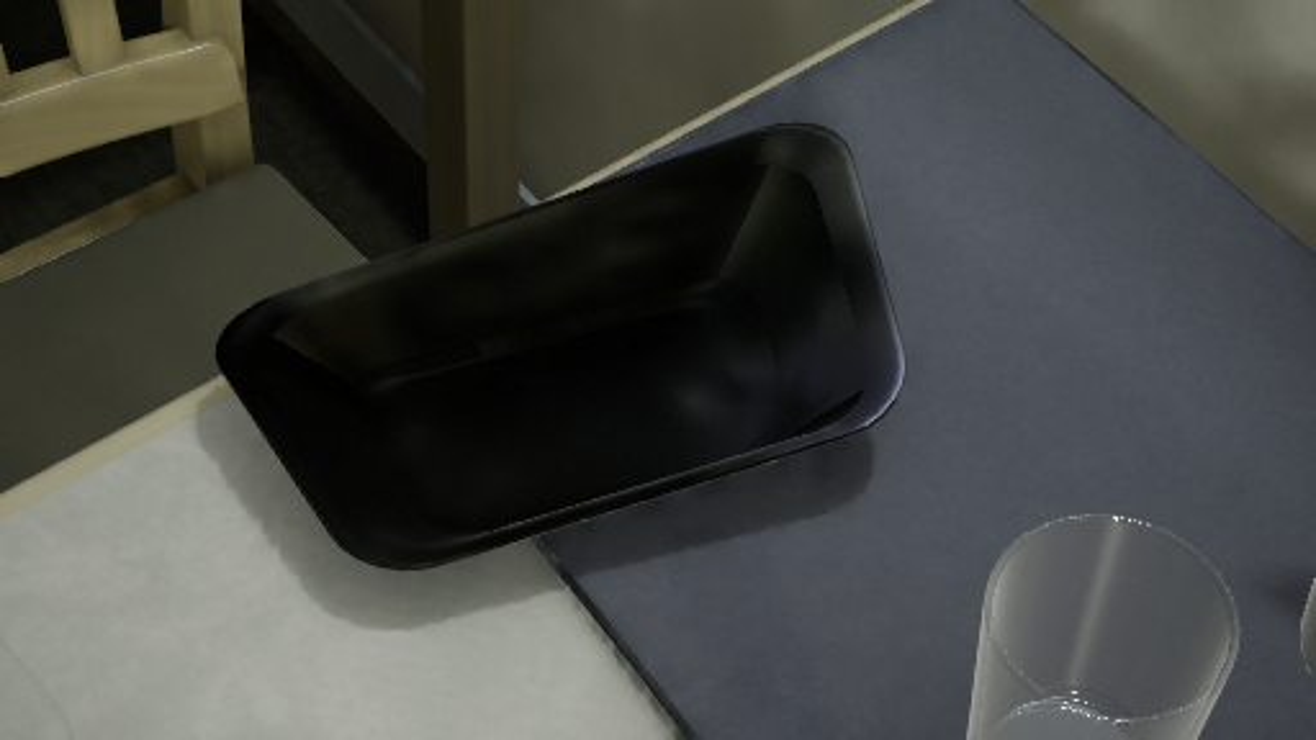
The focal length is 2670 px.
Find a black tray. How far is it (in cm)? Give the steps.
Position in the image: (731, 358)
Endpoints: (280, 462), (878, 257)
Span in pixels = sqrt((878 - 280)**2 + (462 - 257)**2) = 632 px
Real span ~ 22.1 cm
Distance from the camera = focal length * real span / span in pixels = 2670 * 22.1 / 632 = 93.4 cm
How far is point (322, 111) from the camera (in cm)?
210.5
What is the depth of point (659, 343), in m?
0.978
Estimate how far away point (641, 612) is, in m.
0.905
